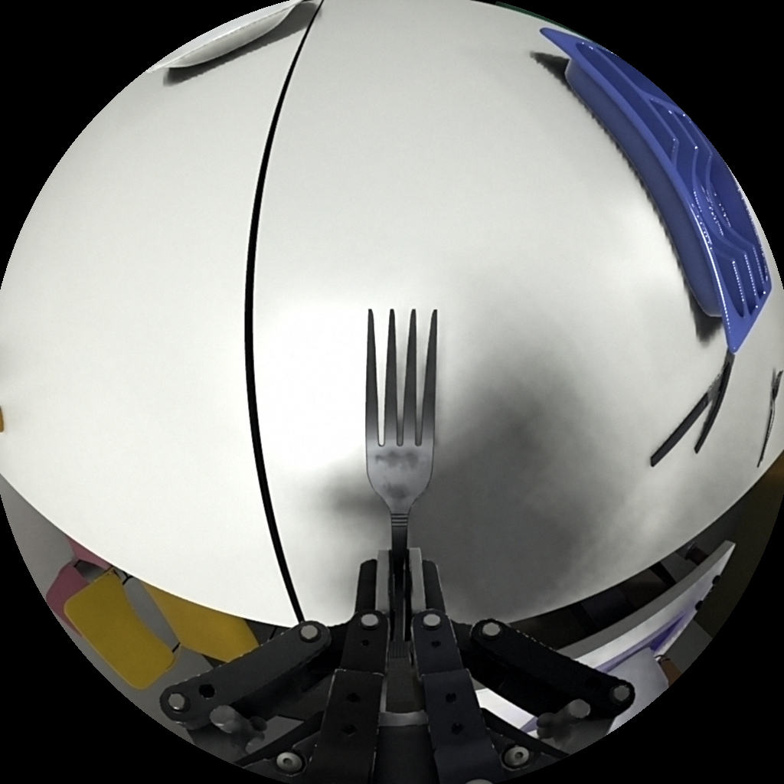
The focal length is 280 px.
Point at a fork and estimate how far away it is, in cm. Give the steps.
Location: (392, 475)
Opposite edges: (369, 482), (428, 484)
Span in the image = sqrt((428 - 369)**2 + (484 - 482)**2) = 59 px
Actual span ~ 2.2 cm
Distance = focal length * actual span / span in the image = 280 * 2.2 / 59 = 10.4 cm
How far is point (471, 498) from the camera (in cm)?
15.1
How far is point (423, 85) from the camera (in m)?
0.12
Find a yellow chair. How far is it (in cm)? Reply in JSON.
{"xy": [194, 630], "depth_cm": 52.9}
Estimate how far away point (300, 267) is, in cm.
13.4
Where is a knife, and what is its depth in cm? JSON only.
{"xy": [698, 411], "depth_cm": 14.4}
